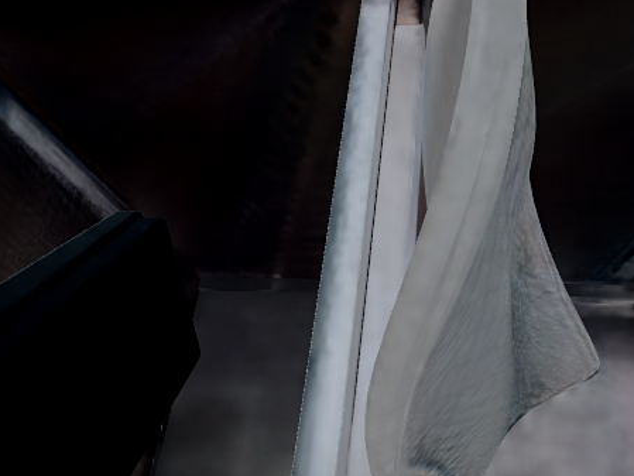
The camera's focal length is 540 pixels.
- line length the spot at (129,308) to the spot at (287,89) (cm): 33
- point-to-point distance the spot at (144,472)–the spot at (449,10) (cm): 57
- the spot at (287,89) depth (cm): 37
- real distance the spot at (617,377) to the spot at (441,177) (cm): 55
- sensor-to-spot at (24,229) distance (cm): 43
